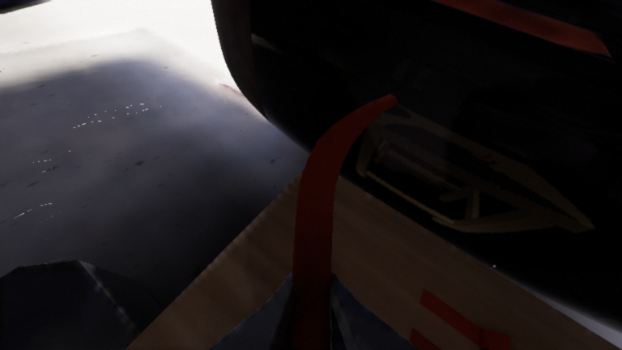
closer to camera: the spot at 276,301 or the spot at 173,89?

spot at 276,301

closer to camera: the spot at 258,319 or the spot at 537,140?

spot at 258,319

Find the depth of the spot at 392,160. [m] Number only.

0.310

Quick one: depth of the spot at 8,303? [m] Number only.

0.329

Given 0.23 m, is the spot at 318,99 nearer the camera than that?

No

What's the straight distance from the spot at 537,140 over to the spot at 276,301? [m] Number only.

0.282

